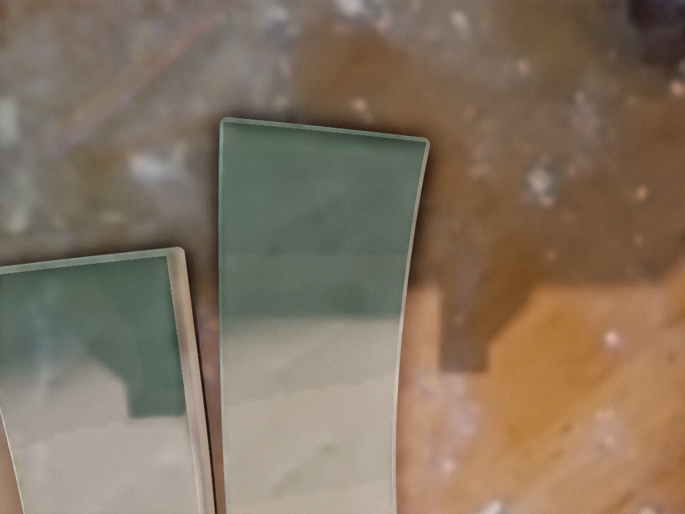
Q: Range to the surface at [43, 387]? A rough figure will do. Reply in plain English.
A: The surface at [43, 387] appears at a camera distance of 0.11m.
Q: Give me the depth of the surface at [401, 249]. A rough figure will do. Reply in plain English.
A: Along the camera's viewing axis, the surface at [401, 249] is 0.11m out.
Q: Estimate depth: the surface at [19, 292]. A rough figure will do. Reply in plain English.
A: Relative to the camera, the surface at [19, 292] sits at a depth of 0.10m.
Q: depth from camera for the surface at [358, 182]
A rough figure will do. Reply in plain English.
A: The surface at [358, 182] is at a depth of 0.10m.
Q: distance camera the surface at [238, 231]
A rough figure will do. Reply in plain English.
A: The camera is separated from the surface at [238, 231] by 0.10m.
